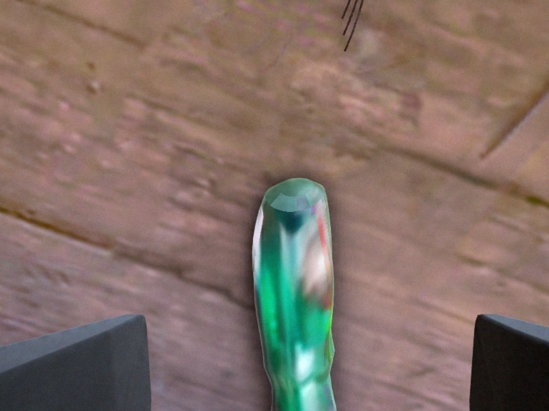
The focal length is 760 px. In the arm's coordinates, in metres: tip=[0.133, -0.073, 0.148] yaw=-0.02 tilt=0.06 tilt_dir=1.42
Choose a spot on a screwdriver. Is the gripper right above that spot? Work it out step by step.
Screwdriver: at (300, 204)
Going straight down, the gripper lands at: (304, 184)
Offset right in the image: about -0.001 m
Offset up in the image: about -0.003 m
Image right, in the arm's axes = (cos(yaw), sin(yaw)) = (cos(-0.02), sin(-0.02)) = (1.000, -0.020)
Image up, in the arm's axes = (-sin(yaw), cos(yaw)) = (0.020, 1.000)
Move = offset right * image right + offset up * image up = -0.001 * (1.000, -0.020) + (-0.003) * (0.020, 1.000) = (-0.001, -0.003) m
Target = tip + move = (0.133, -0.073) + (-0.001, -0.003) = (0.132, -0.076) m
Length of the move = sqrt((-0.001)^2 + (-0.003)^2) = 0.003 m
Lined up (within 0.02 m)? 0.003 < 0.02, so yes
